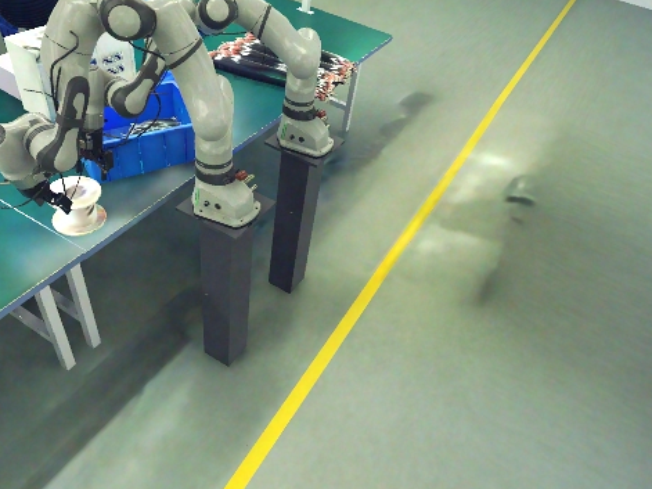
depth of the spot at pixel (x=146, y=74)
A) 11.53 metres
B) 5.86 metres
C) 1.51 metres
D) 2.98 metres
C)
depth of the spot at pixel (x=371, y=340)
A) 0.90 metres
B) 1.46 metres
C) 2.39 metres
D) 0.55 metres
C)
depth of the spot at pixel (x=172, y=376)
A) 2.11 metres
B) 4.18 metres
A)
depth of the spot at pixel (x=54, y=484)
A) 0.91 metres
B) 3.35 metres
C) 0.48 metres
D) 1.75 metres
D)
